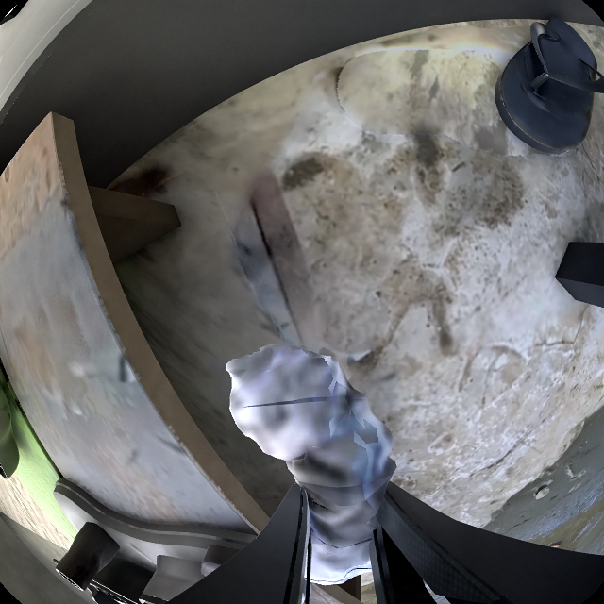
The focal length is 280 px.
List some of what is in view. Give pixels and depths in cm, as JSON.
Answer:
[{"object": "dark blue flip flop", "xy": [522, 83], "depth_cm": 15.5}, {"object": "white cloth rag", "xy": [348, 469], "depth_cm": 5.6}]

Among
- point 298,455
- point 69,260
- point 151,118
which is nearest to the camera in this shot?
point 298,455

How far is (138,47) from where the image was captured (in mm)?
104

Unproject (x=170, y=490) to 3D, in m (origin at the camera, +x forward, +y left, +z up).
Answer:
(0.115, 0.069, -0.099)

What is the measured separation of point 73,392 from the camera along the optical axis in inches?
4.34

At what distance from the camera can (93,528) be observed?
0.113 meters

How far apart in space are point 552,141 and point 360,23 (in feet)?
0.671

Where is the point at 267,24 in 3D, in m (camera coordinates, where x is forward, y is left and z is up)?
(0.132, 0.025, 0.198)

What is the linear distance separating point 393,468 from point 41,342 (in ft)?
0.564

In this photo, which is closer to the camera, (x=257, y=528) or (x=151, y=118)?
(x=257, y=528)

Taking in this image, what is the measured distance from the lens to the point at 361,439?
0.062 meters

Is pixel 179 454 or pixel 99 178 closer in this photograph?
pixel 179 454

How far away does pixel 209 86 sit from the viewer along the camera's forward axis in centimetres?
17.9

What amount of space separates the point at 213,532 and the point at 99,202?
0.201 metres

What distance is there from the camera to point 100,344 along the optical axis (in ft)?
0.331

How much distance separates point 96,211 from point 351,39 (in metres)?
0.251

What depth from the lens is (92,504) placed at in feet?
0.413

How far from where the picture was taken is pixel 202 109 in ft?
0.676
